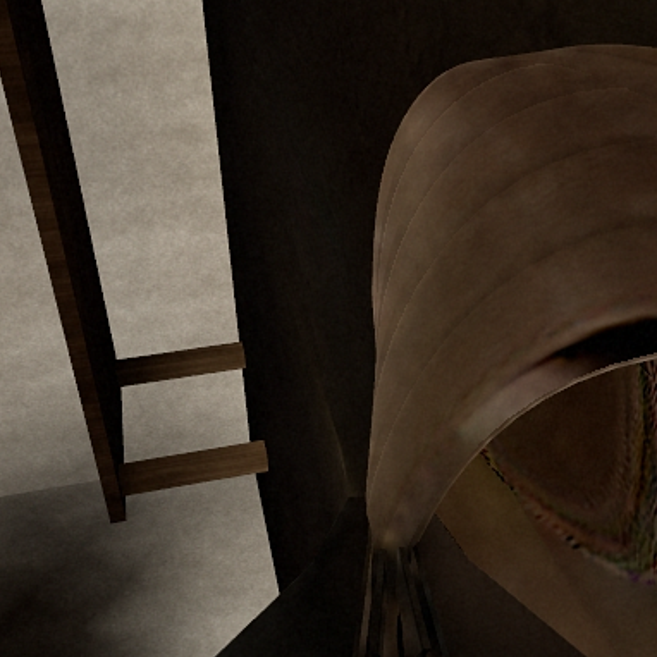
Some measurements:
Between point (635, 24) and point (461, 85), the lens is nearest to point (461, 85).
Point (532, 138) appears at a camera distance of 15.3 centimetres.
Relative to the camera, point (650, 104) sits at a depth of 15.2 centimetres.
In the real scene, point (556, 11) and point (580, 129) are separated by 19.2 centimetres, point to point.
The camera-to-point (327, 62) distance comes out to 75.7 centimetres.
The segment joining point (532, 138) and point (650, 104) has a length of 2.1 centimetres.
